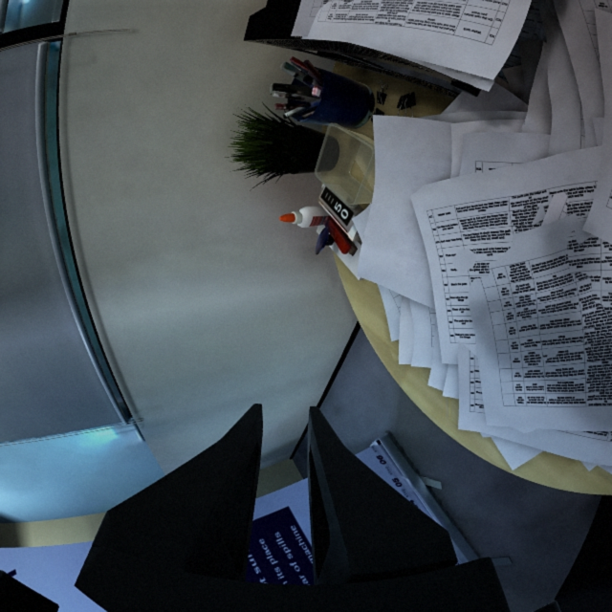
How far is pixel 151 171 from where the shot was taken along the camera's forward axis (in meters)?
0.468

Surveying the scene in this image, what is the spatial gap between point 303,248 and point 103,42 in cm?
66.3

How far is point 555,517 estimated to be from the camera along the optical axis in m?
0.504

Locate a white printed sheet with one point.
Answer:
(501, 199)

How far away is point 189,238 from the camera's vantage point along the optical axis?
0.606m

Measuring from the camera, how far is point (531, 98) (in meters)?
0.164

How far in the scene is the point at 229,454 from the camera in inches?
2.66

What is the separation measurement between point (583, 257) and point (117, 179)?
66.8 centimetres

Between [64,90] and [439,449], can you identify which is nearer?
[64,90]

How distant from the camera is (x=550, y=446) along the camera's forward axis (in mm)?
228

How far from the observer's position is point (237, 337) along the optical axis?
896 mm

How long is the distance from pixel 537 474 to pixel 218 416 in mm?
1151

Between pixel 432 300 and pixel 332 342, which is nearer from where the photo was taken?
pixel 432 300

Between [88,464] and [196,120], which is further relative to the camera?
[88,464]

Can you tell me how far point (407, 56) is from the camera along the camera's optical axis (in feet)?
0.570

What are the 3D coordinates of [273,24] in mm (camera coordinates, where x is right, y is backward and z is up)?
(-47, -295, 401)

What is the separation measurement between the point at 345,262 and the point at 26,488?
5.906 ft

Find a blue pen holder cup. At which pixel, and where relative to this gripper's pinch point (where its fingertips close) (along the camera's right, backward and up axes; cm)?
(346, 100), offset (6.6, -24.5, 33.5)

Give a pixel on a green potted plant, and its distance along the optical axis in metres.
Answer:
(275, 140), 0.410 metres

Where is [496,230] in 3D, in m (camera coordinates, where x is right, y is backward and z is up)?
(0.188, -0.250, 0.074)
